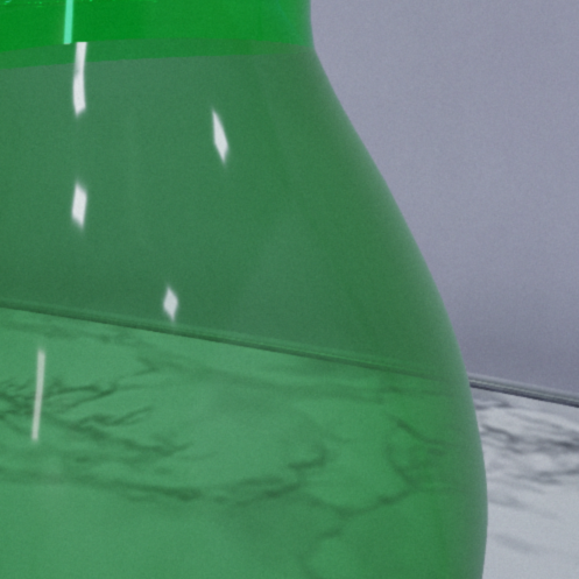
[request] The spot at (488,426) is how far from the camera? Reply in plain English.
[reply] Its depth is about 24.6 cm.
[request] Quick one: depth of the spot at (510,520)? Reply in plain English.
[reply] Close to 18.9 cm.
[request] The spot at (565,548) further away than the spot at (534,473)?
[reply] no
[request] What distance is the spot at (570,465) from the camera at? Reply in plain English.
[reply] Somewhere near 22.1 cm.
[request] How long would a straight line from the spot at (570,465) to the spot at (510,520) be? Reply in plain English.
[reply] ~5.1 cm
